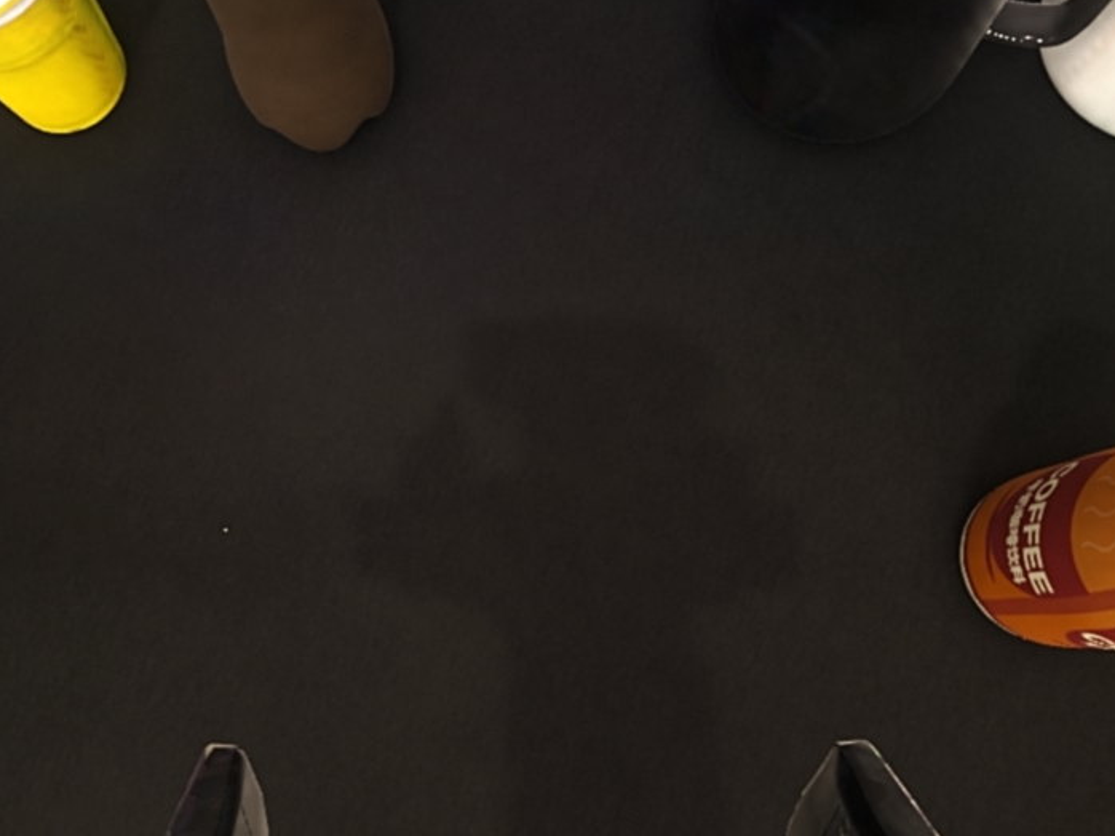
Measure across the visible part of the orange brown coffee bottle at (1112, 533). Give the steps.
Actual size: about 5.9 cm
Endpoints: (1112, 449), (1112, 648)
Apparent size = 648 - 449 = 199 px
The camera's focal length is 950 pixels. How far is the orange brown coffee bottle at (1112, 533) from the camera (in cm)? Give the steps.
Distance from the camera = focal length * actual size / apparent size = 950 * 5.9 / 199 = 28.2 cm
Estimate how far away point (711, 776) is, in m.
0.34
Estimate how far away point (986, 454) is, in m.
0.34
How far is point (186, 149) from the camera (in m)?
0.38
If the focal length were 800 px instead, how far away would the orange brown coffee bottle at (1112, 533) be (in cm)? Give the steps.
Distance from the camera = focal length * actual size / apparent size = 800 * 5.9 / 199 = 23.7 cm
